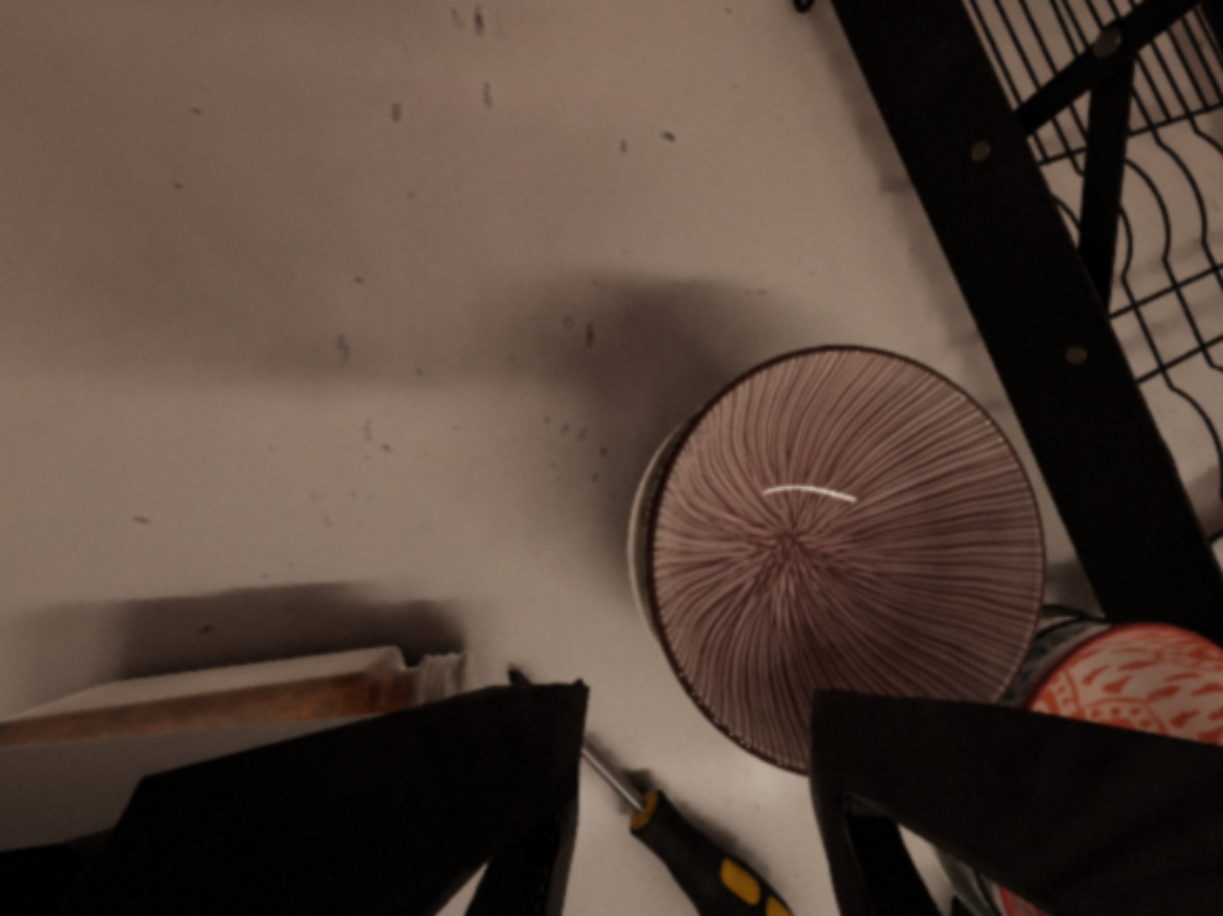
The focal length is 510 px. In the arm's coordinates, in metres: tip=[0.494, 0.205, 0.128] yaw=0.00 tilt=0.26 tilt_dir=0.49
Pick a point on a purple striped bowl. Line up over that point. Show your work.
Purple striped bowl: at (765, 605)
Spot straight below the gripper: (588, 605)
Gap right in the image ≈ 0.056 m
Gap up in the image ≈ 0.005 m
Image right, in the arm's axes = (cos(yaw), sin(yaw)) = (cos(0.00), sin(0.00)) = (1.000, 0.000)
Image up, in the arm's axes = (-sin(yaw), cos(yaw)) = (0.000, 1.000)
Move = gap right · image right + gap up · image up = 0.056 · (1.000, 0.000) + 0.005 · (0.000, 1.000) = (0.056, 0.005) m
Target = tip + move = (0.494, 0.205) + (0.056, 0.005) = (0.550, 0.210) m
Length of the move = √(0.056² + 0.005²) = 0.056 m
Lined up already (within 0.02 m)? 0.056 ≥ 0.02, so no
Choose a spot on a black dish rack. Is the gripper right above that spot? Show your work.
Black dish rack: at (906, 30)
Spot straight below the gripper: (588, 605)
Gap right in the image ≈ 0.129 m
Gap up in the image ≈ 0.248 m
Image right, in the arm's axes = (cos(yaw), sin(yaw)) = (cos(0.00), sin(0.00)) = (1.000, 0.000)
Image up, in the arm's axes = (-sin(yaw), cos(yaw)) = (0.000, 1.000)
Move = gap right · image right + gap up · image up = 0.129 · (1.000, 0.000) + 0.248 · (0.000, 1.000) = (0.129, 0.248) m
Target = tip + move = (0.494, 0.205) + (0.129, 0.248) = (0.623, 0.453) m
Length of the move = √(0.129² + 0.248²) = 0.280 m
Lined up (within 0.02 m)? 0.280 ≥ 0.02, so no
